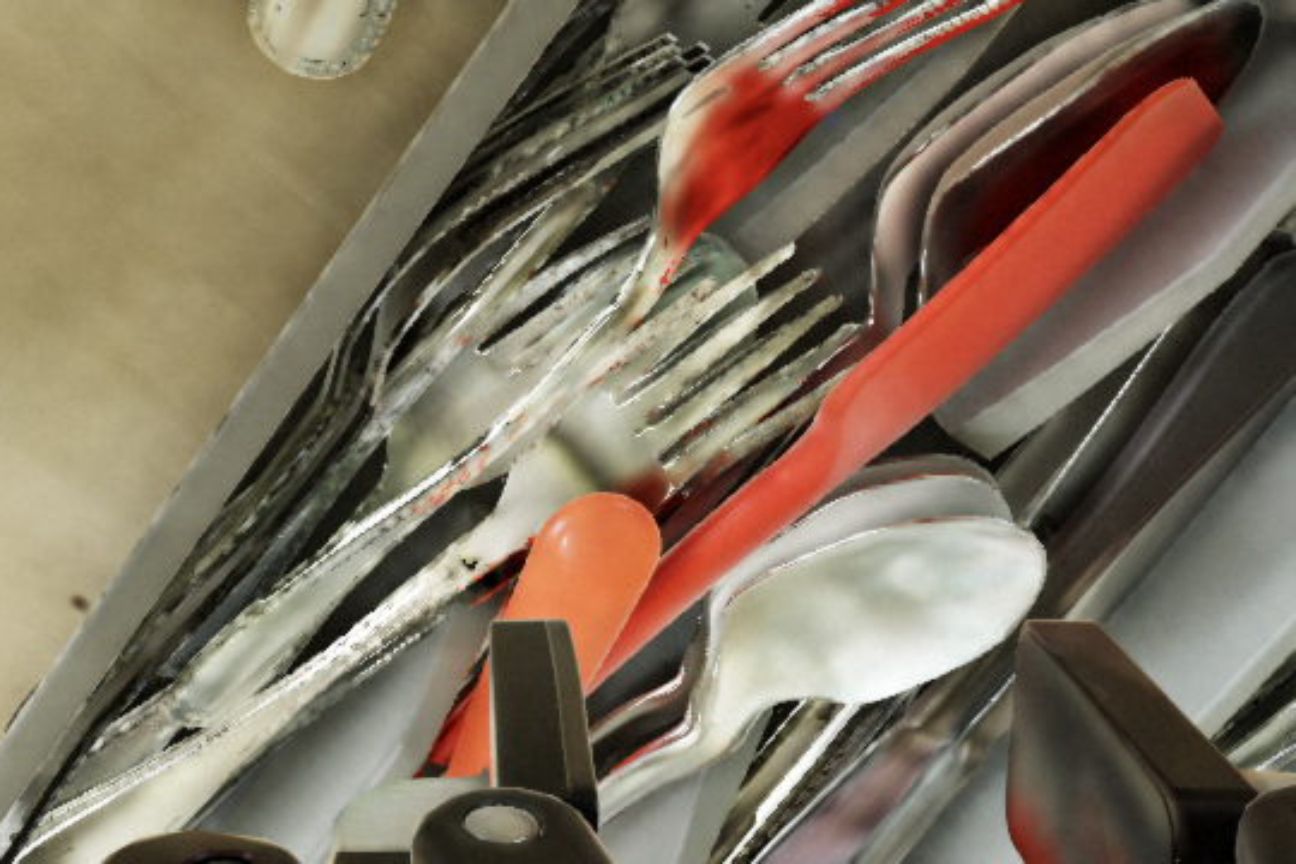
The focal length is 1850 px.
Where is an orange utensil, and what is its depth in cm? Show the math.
Location: (603, 558)
Opposite edges: (530, 551), (631, 609)
Apparent size = sqrt((631 - 530)^2 + (609 - 551)^2) = 116 px
Actual size: about 2.1 cm
Distance from the camera = focal length * actual size / apparent size = 1850 * 2.1 / 116 = 33.5 cm
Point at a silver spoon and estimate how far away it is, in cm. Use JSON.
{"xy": [877, 630], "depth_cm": 34.9}
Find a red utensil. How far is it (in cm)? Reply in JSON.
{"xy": [884, 404], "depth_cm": 31.1}
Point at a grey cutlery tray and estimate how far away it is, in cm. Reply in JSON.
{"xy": [397, 202], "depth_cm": 28.3}
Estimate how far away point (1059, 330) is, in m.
0.330
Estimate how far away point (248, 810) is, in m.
0.369
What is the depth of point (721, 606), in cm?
35.6
